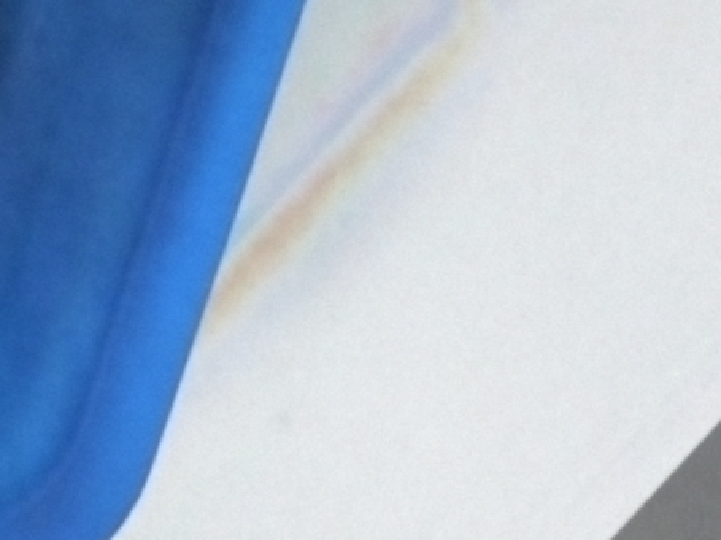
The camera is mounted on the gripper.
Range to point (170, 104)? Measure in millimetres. Approximately 207 millimeters.
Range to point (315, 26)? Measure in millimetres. Approximately 289 millimeters.
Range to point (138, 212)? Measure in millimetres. Approximately 210 millimeters.
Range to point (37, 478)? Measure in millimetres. Approximately 217 millimeters.
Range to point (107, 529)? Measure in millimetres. Approximately 220 millimeters.
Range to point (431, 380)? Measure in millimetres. Approximately 319 millimeters.
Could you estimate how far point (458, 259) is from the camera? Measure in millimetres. Somewhere near 312 millimeters.
